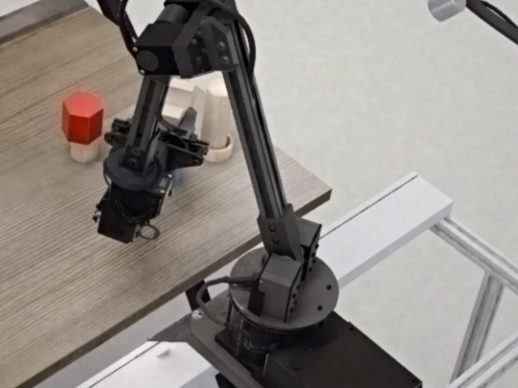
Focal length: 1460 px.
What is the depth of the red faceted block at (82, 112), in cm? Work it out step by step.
True size ≈ 5.4 cm
Edge pixels: (81, 143), (83, 92)
Size in pixels = √((83 - 81)² + (143 - 92)²) = 51 px
Depth = focal length × true size / size in pixels = 1460 × 5.4 / 51 = 154.6 cm
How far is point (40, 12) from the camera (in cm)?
175.0
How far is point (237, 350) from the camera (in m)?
1.363
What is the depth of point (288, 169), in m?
1.601
